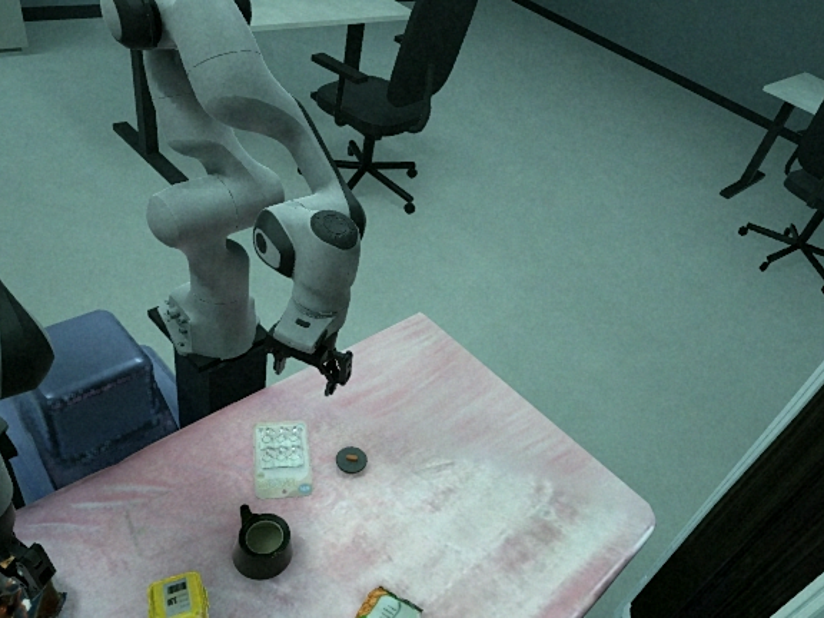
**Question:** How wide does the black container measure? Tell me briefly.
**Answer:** The black container: about 0.091 meters.

